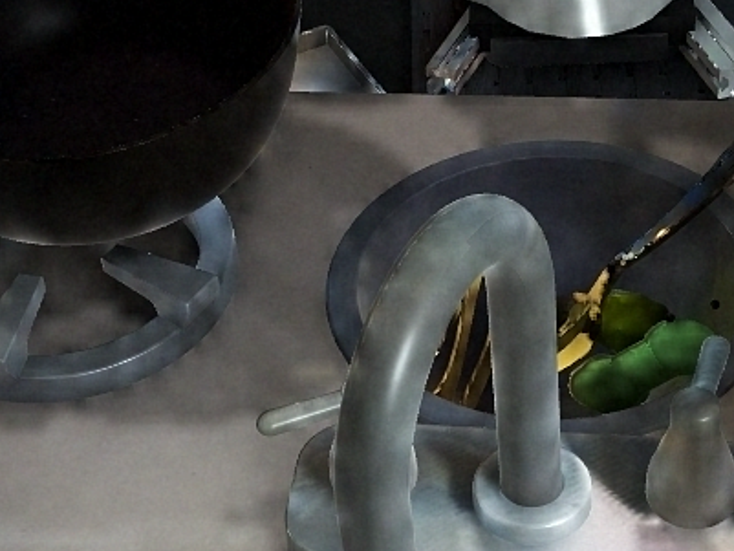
### Is pixel (584, 262) or is pixel (453, 542) the farther one from the camera?
pixel (584, 262)

### Guess how far pixel (561, 64) is from the lens. Measure in meters.
1.375

### What's the depth of the black bowl at (138, 6) in this frame (meters)?
0.734

### what is distance of pixel (667, 140) to the camera
Measure in meters.
0.718

### Camera-to-pixel (151, 533) range (meters)?
0.589

### Find the depth of pixel (639, 310). Measure in meters.
0.686

### How far away from the viewer does pixel (112, 193) sit (meters)?
0.608

